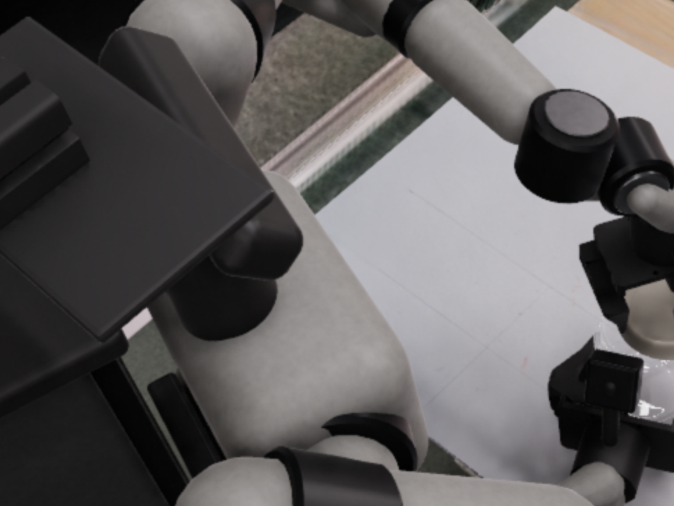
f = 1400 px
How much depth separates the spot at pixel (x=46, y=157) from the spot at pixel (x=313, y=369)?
20.7 cm
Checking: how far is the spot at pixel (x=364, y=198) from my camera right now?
146.9 cm
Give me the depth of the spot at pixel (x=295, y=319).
79.0 cm
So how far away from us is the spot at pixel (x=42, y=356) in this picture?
70.4 cm
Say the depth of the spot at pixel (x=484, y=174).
145.9 cm
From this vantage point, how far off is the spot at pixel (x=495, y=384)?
130.0 cm
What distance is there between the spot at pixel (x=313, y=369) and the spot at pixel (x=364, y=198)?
71.3 cm
